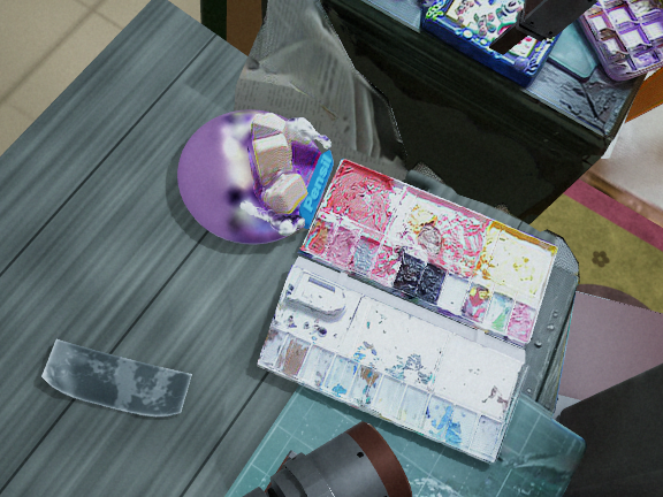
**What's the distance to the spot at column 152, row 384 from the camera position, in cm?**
The spot at column 152, row 384 appears at a camera distance of 89.6cm.

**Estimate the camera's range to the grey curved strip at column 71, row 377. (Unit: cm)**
The grey curved strip at column 71, row 377 sits 88.3cm from the camera.

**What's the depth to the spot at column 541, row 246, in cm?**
Along the camera's viewing axis, the spot at column 541, row 246 is 101.2cm out.

